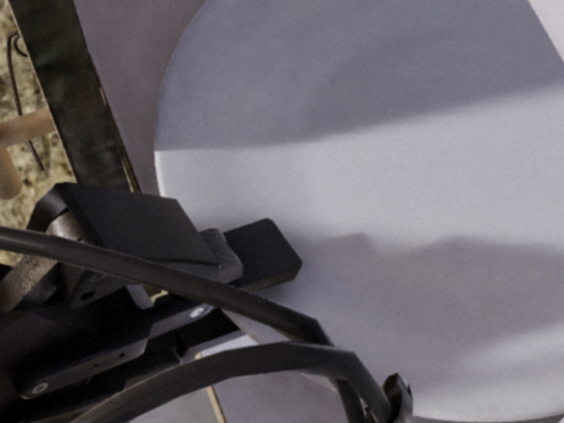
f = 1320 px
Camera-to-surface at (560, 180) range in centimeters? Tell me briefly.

Roughly 47.9 centimeters.

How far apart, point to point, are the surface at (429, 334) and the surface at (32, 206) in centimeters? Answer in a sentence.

It's about 87.0 centimeters.

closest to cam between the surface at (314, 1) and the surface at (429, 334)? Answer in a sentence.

The surface at (429, 334) is the nearer one.

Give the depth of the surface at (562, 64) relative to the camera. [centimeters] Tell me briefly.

Approximately 50.5 centimeters.

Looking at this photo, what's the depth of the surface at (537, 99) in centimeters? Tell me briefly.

49.7 centimeters, roughly.

